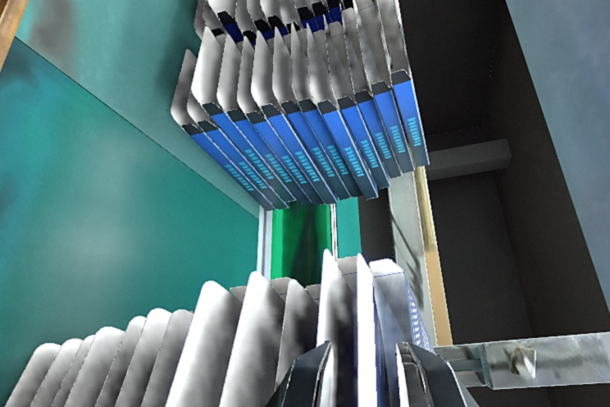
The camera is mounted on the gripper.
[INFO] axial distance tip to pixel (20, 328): 5.8 centimetres.
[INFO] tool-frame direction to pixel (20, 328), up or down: Down.
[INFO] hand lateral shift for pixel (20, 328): 17.8 centimetres left.
